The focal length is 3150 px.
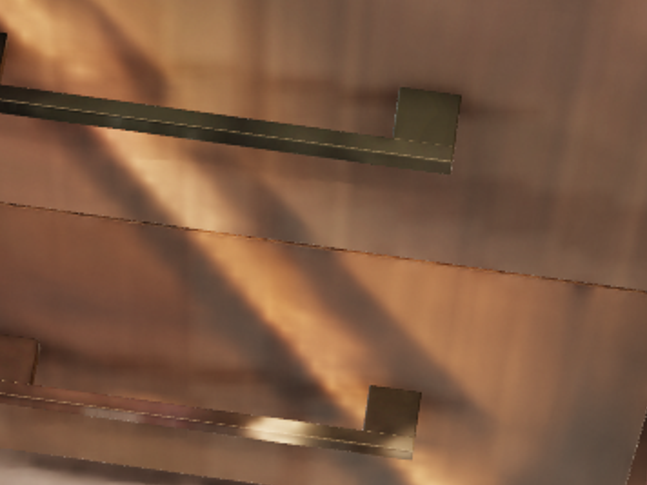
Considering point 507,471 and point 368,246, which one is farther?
point 507,471

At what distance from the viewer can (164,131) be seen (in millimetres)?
1297

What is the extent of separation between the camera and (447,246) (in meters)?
1.415

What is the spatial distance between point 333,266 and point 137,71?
0.559 ft

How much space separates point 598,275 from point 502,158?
10.3cm

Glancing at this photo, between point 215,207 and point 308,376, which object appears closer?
point 215,207

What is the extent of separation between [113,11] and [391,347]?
11.51 inches

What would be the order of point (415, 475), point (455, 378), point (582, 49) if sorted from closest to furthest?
1. point (582, 49)
2. point (455, 378)
3. point (415, 475)

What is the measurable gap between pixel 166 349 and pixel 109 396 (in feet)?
0.118

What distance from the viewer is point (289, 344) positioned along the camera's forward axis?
152.1 cm

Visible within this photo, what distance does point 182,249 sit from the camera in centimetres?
145.3

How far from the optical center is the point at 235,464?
1650 millimetres

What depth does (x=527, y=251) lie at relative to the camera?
1409 mm

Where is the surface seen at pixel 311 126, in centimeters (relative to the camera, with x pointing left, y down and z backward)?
(0.5, -4.9, -134.1)

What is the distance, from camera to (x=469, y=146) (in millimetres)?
1337

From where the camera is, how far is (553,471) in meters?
1.604

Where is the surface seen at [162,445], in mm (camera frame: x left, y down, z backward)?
(84, 106, -1643)
